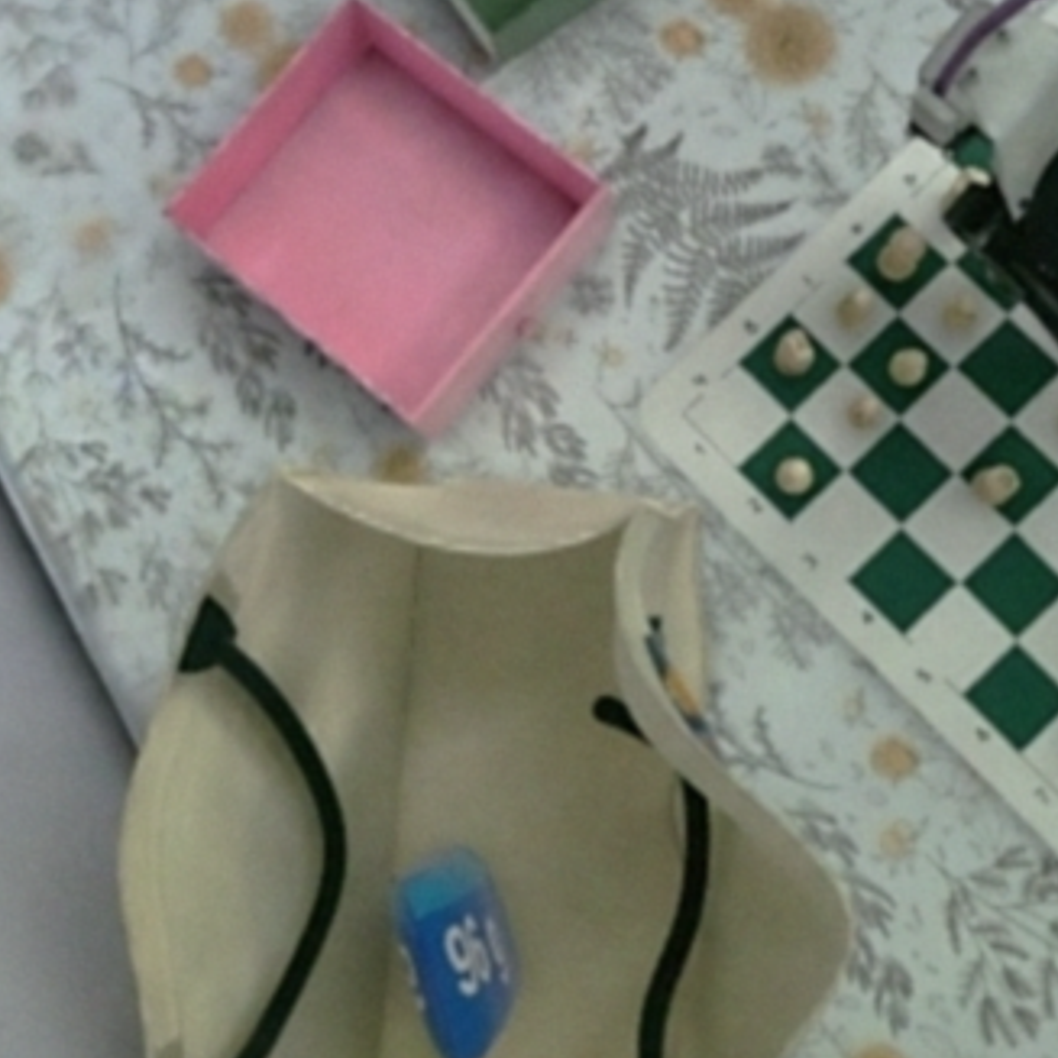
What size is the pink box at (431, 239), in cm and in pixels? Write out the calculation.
Physical span ≈ 17.9 cm
Edges: (262, 96), (534, 326)
Span in the image = sqrt((534 - 262)^2 + (326 - 96)^2) = 356 px
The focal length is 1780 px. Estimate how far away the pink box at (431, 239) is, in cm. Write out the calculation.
Distance = focal length * physical span / span in the image = 1780 * 17.9 / 356 = 89.5 cm
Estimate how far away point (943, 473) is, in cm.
87.1
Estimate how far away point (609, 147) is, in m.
0.933
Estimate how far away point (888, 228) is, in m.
0.899
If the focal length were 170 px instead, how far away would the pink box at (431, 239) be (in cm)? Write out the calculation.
Distance = focal length * physical span / span in the image = 170 * 17.9 / 356 = 8.5 cm
